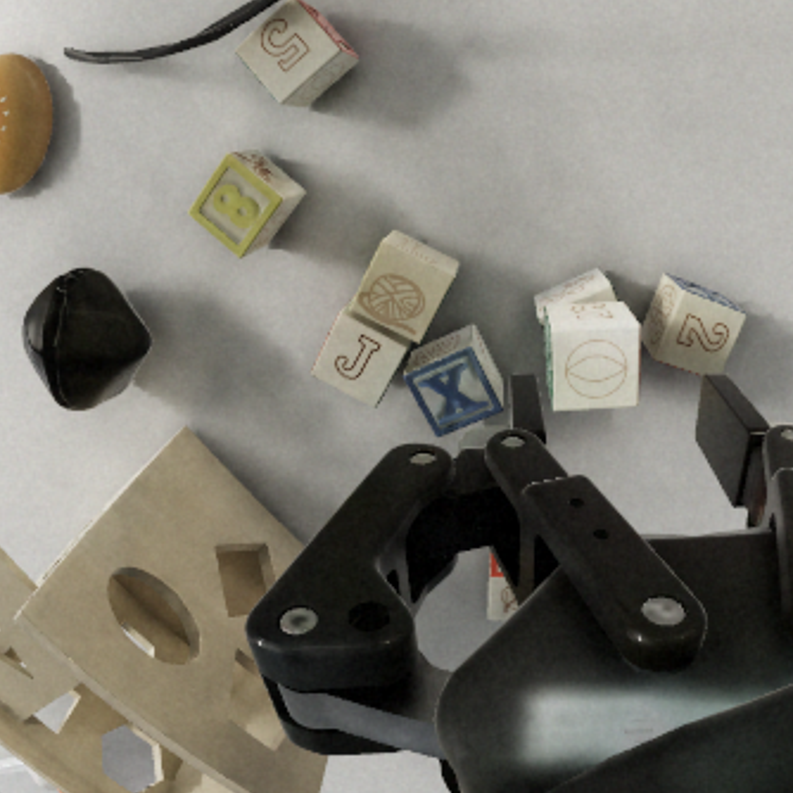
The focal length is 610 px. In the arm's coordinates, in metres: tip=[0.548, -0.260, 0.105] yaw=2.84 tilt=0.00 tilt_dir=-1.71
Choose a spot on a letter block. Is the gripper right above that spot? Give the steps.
Letter block: at (366, 366)
Where the gripper would land: (600, 366)
Error right in the picture: about -0.085 m
Error up in the picture: about -0.012 m
Picture right, in the arm's axes = (cos(yaw), sin(yaw)) = (cos(2.84), sin(2.84)) = (-0.955, 0.297)
Picture up, in the arm's axes = (-sin(yaw), cos(yaw)) = (-0.297, -0.955)
Move = error right * picture right + error up * picture up = -0.085 * (-0.955, 0.297) + (-0.012) * (-0.297, -0.955) = (0.085, -0.014) m
Target = tip + move = (0.548, -0.260) + (0.085, -0.014) = (0.633, -0.274) m
Distance to move = sqrt(0.085^2 + (-0.014)^2) = 0.086 m
Lined up (within 0.02 m)? 0.086 >= 0.02, so no
